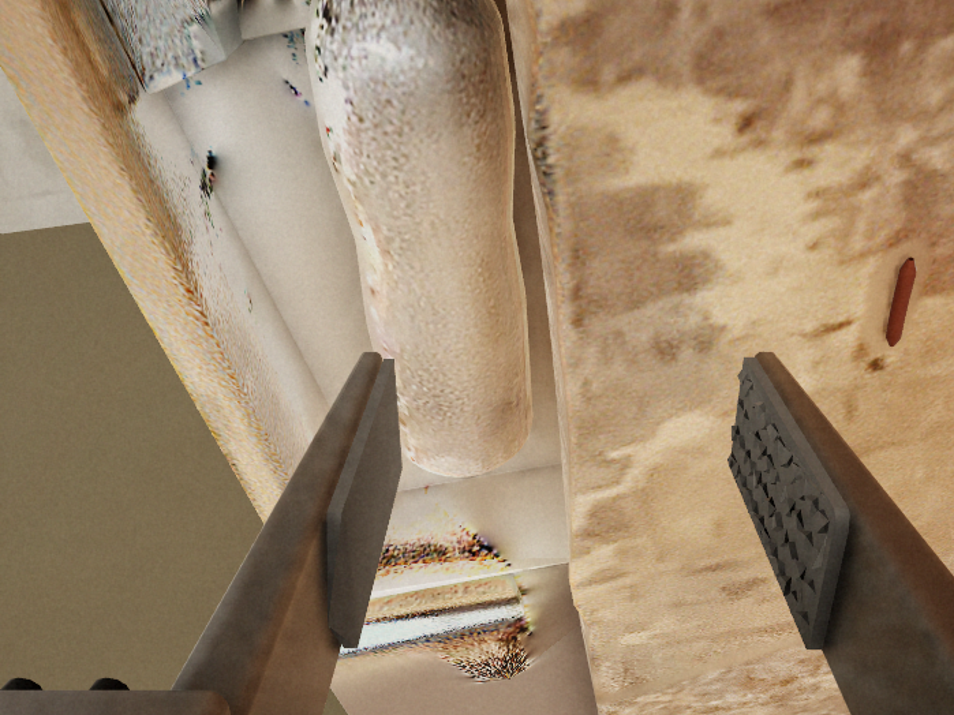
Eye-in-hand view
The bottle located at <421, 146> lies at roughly 8.5 inches from the camera.
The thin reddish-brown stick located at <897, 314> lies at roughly 9.0 inches from the camera.
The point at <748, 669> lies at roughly 15.7 inches from the camera.
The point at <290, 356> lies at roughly 12.7 inches from the camera.
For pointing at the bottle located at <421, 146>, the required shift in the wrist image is up.
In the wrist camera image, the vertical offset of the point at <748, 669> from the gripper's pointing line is 9.1 inches down.
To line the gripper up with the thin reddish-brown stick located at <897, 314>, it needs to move 3.8 inches to the right.
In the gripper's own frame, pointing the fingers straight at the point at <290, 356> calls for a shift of 4.0 inches to the left and 2.4 inches down.
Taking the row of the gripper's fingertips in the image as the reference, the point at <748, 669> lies below it.
